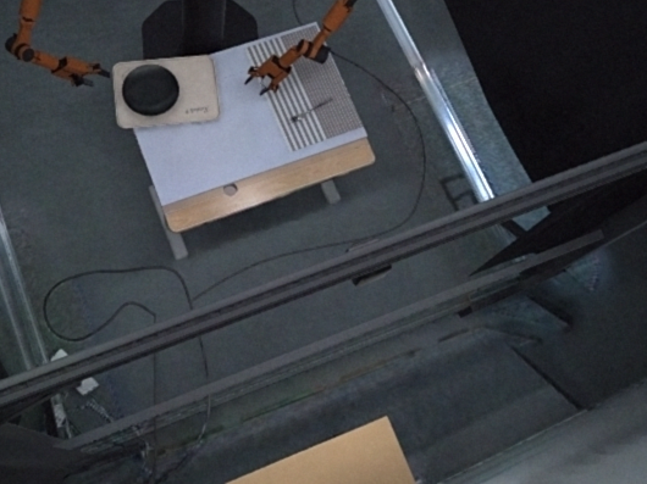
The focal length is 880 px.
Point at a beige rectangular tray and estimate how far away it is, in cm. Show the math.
Pixel: (189, 76)
Endpoints: (114, 96), (217, 87)
Size in pixels = sqrt((217 - 114)**2 + (96 - 87)**2) = 103 px
Actual size ~ 37.5 cm
Distance = focal length * actual size / size in pixels = 880 * 37.5 / 103 = 320.4 cm
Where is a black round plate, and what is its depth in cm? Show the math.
Pixel: (154, 98)
Endpoints: (122, 90), (179, 90)
Size in pixels = 179 - 122 = 57 px
Actual size ~ 20.7 cm
Distance = focal length * actual size / size in pixels = 880 * 20.7 / 57 = 319.6 cm
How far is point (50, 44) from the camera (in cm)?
390.6
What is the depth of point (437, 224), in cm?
157.2
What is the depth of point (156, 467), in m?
3.38
